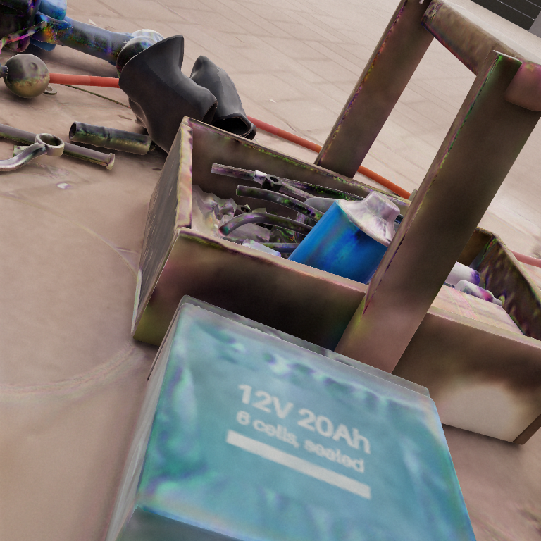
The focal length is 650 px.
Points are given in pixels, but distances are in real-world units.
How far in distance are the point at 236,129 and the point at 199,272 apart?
0.35 metres

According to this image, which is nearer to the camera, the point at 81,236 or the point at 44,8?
the point at 81,236

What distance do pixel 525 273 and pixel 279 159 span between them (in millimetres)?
262

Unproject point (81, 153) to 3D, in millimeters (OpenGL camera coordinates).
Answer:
(-188, 116, -642)

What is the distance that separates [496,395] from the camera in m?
0.53

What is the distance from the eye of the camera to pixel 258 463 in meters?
0.32

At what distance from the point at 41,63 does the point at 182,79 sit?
16.2cm

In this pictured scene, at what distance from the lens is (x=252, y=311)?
1.500 feet

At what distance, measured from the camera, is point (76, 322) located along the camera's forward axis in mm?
458

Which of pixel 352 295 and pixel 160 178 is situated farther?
pixel 160 178

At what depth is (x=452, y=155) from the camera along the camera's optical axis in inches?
15.61

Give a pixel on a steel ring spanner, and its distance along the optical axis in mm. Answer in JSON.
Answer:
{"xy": [48, 150], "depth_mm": 597}

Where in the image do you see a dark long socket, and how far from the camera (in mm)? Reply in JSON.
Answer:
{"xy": [111, 134], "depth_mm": 682}

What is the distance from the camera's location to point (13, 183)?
567 mm

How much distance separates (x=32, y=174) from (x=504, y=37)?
1.354 ft

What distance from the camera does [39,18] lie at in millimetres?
788

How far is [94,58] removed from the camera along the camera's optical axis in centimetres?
90.6

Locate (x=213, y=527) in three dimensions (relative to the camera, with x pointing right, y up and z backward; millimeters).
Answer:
(-25, -111, -278)

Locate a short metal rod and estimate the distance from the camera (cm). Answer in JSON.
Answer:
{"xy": [105, 162], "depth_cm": 65.1}

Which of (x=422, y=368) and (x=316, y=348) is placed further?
(x=422, y=368)
